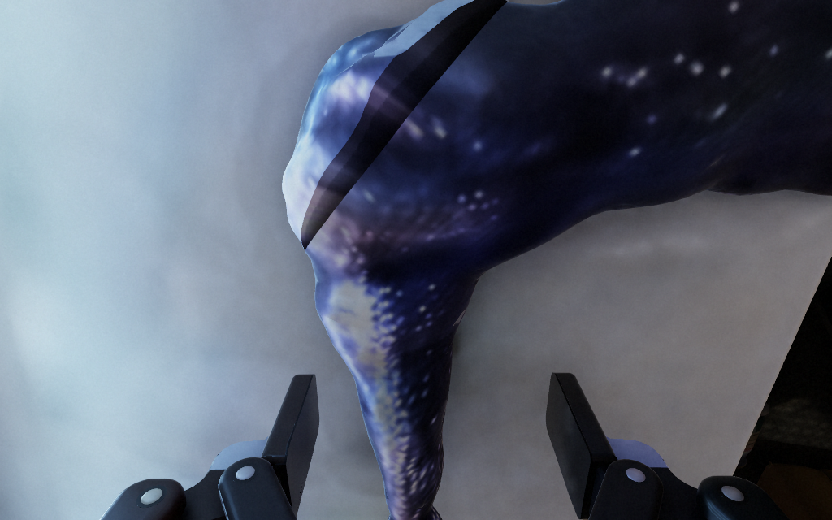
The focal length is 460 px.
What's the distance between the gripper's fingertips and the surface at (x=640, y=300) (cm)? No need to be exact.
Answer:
9cm
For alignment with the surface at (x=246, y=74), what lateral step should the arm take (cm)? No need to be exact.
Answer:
7cm to the left
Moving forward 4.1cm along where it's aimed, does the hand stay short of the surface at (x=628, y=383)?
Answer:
no
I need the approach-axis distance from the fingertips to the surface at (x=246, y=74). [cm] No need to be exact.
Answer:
4cm
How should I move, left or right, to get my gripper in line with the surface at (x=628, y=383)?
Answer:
right
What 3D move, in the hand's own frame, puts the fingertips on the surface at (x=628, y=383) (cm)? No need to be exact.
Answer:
8cm to the right / 2cm down / 2cm forward
